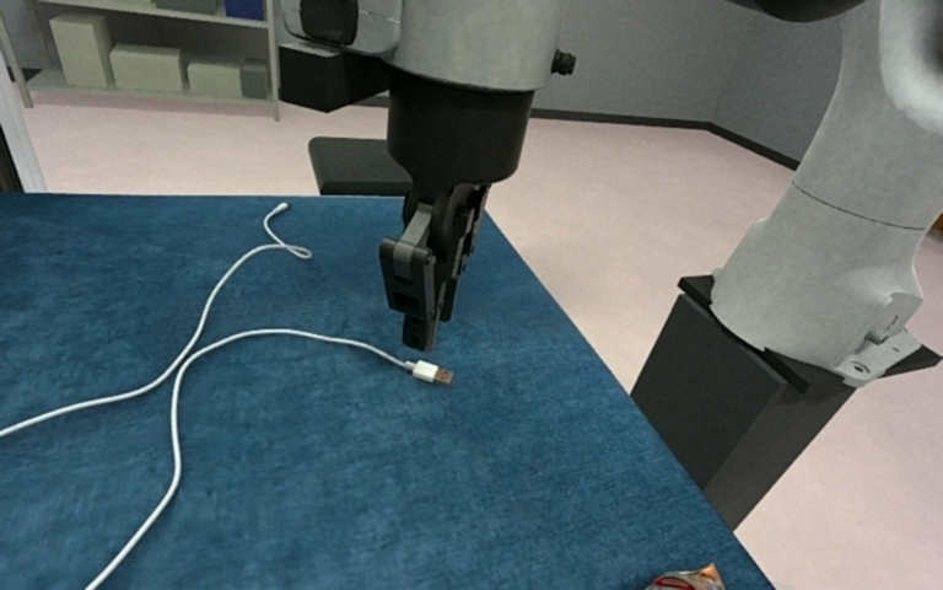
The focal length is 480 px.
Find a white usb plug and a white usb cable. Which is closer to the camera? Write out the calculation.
White usb plug: at (421, 373), depth: about 35.9 cm
White usb cable: at (114, 562), depth: about 22.1 cm
Comparison: 22.1 < 35.9
Closer: white usb cable
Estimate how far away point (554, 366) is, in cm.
39.9
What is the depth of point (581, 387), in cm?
38.4
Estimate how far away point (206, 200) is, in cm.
53.3
